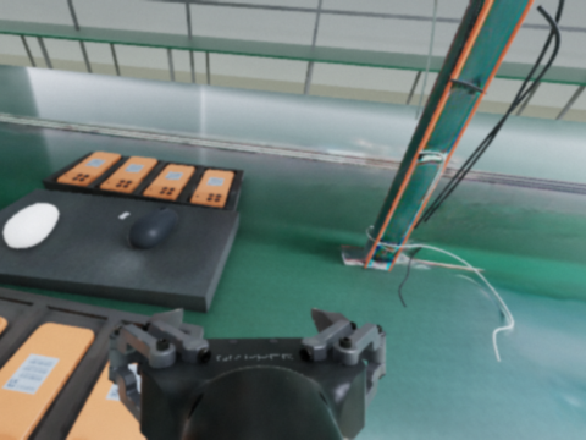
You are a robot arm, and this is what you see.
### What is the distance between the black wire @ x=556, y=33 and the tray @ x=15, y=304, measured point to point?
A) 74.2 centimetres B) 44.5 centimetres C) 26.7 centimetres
A)

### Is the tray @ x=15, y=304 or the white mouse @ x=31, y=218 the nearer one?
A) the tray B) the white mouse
A)

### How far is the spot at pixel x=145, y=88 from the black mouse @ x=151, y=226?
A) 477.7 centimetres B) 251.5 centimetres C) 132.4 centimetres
C)

